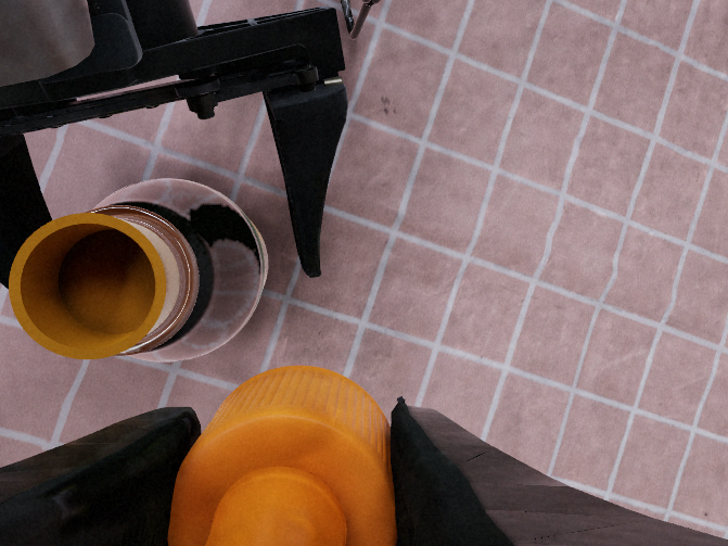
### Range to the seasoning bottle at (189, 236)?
116 mm

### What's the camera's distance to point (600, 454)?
275 mm

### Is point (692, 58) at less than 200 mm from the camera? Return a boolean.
false

